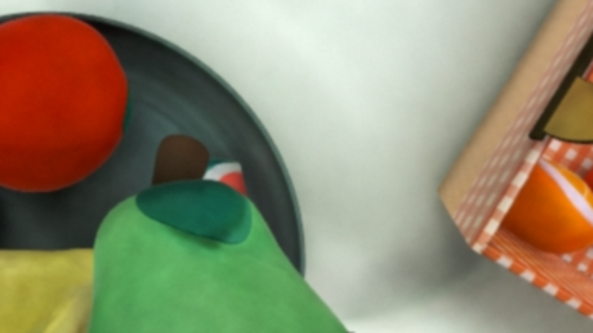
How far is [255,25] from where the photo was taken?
0.265 meters

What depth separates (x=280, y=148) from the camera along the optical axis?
275 millimetres

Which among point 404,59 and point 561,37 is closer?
point 561,37

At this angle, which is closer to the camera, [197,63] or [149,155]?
[197,63]

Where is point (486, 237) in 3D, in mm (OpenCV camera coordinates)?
(68, 26, 189)

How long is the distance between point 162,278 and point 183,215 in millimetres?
17

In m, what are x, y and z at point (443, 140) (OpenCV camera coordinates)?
(0.082, -0.015, 0.289)

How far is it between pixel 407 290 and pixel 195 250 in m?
0.223

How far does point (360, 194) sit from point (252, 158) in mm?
70

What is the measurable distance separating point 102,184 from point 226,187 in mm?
164

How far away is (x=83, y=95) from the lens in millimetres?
185

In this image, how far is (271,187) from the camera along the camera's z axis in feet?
0.836

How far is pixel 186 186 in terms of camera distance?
0.370 feet

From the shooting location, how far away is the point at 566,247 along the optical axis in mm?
250

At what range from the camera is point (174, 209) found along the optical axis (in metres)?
0.104

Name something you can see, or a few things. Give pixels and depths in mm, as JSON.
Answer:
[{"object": "red plush tomato", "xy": [8, 118], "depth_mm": 171}]

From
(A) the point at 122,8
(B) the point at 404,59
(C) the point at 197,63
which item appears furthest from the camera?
(B) the point at 404,59

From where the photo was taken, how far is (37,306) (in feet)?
0.637
